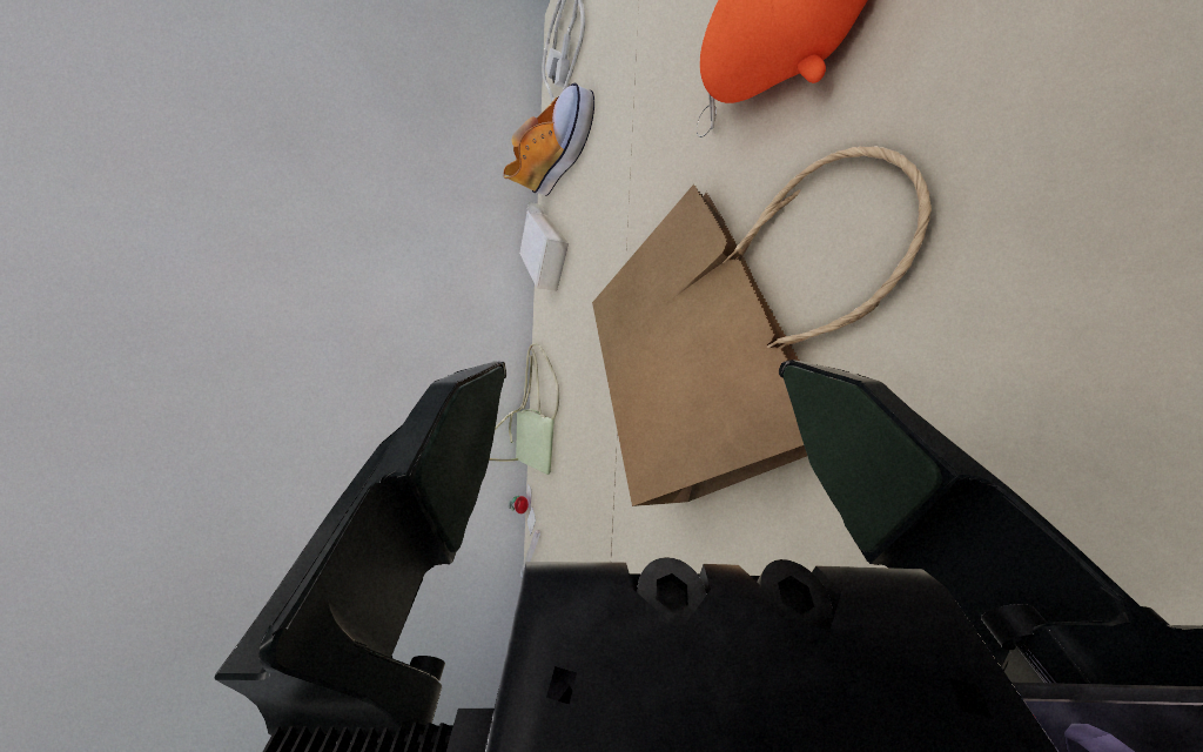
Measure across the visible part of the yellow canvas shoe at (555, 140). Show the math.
Real size ~ 10.3 cm
Endpoints: (529, 118), (577, 159)
Size in the image = sqrt((577 - 529)**2 + (159 - 118)**2) = 63 px
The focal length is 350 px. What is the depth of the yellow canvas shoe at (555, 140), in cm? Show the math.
Depth = focal length * real size / size in the image = 350 * 10.3 / 63 = 57.2 cm
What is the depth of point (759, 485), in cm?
24.4
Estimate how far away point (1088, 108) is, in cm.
12.5
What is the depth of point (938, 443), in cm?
6.1
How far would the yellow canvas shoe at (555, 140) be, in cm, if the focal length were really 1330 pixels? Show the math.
Depth = focal length * real size / size in the image = 1330 * 10.3 / 63 = 217.4 cm
